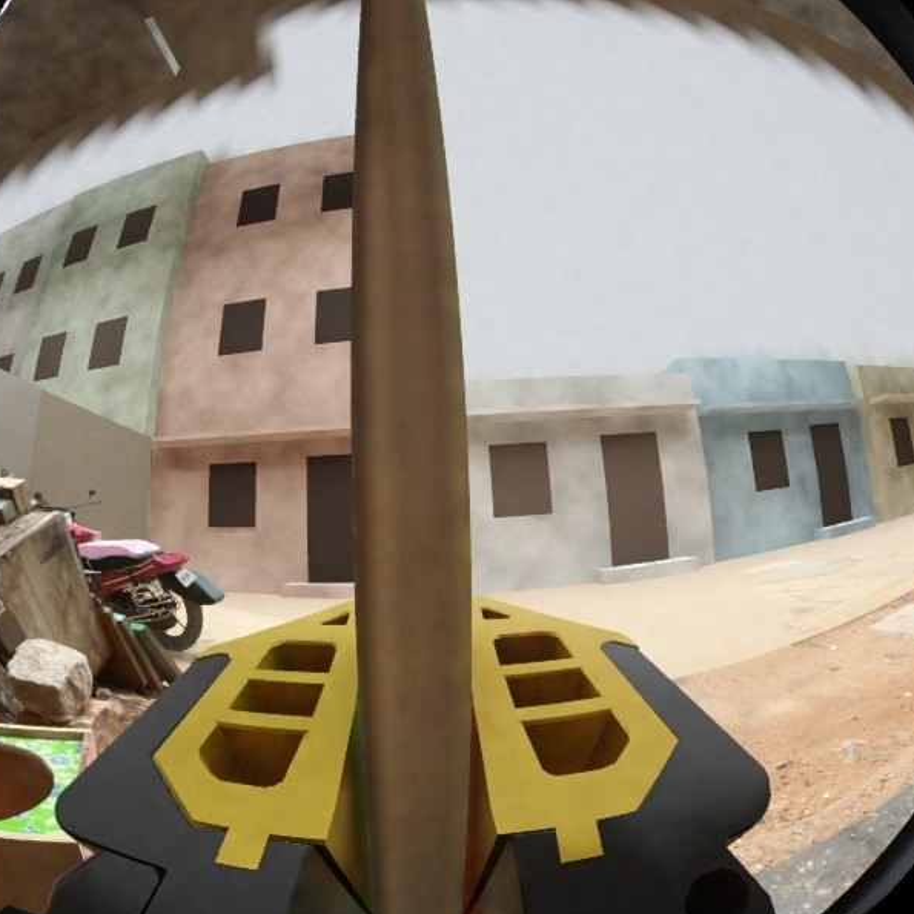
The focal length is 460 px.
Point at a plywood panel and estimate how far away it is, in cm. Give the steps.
Pixel: (400, 295)
Edges: (351, 454), (468, 451)
Size in pixels = √((468 − 351)² + (454 − 451)²) = 117 px
Physical size ≈ 1.2 cm
Depth = focal length × physical size / size in pixels = 460 × 1.2 / 117 = 4.7 cm
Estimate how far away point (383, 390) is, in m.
0.048
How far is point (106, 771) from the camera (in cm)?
3.1
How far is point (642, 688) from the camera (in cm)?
4.5
